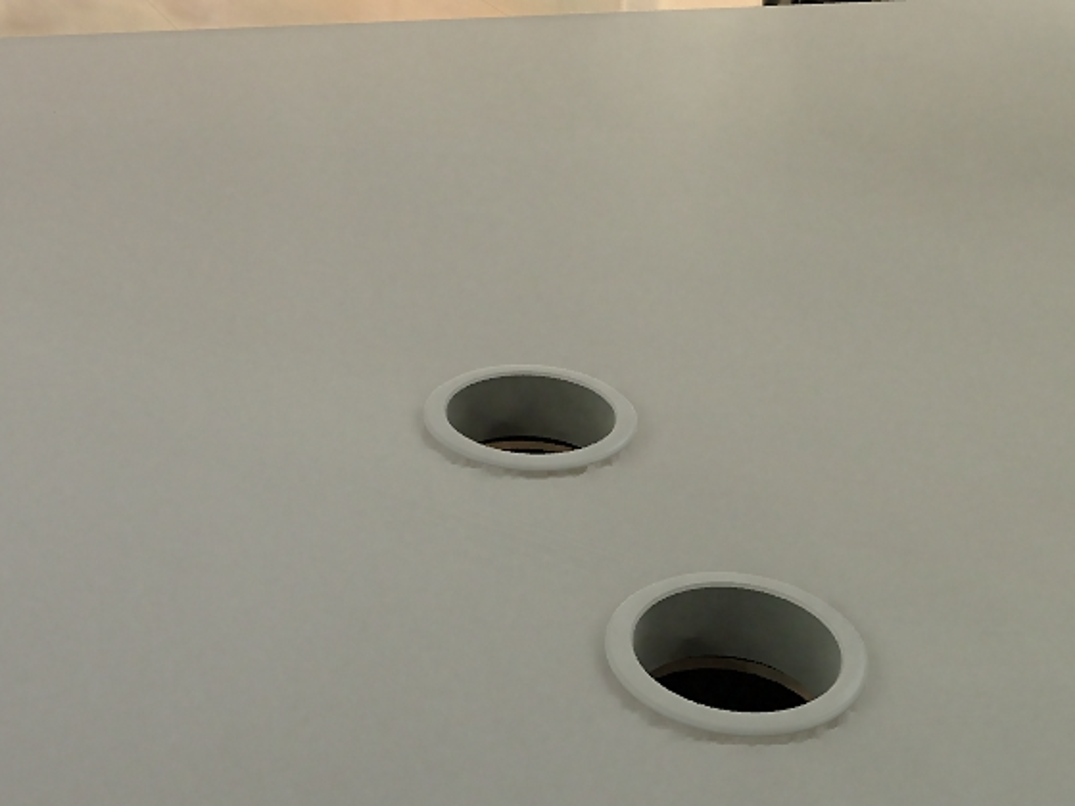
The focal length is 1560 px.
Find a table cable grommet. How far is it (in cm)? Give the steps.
Pixel: (665, 618)
Edges: (606, 628), (867, 680)
Apparent size = √((867 - 606)² + (680 - 628)²) = 266 px
Physical size ≈ 6.4 cm
Depth = focal length × physical size / apparent size = 1560 × 6.4 / 266 = 37.5 cm
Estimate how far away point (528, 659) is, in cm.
37.3
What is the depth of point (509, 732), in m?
0.35
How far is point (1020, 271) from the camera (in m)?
0.62
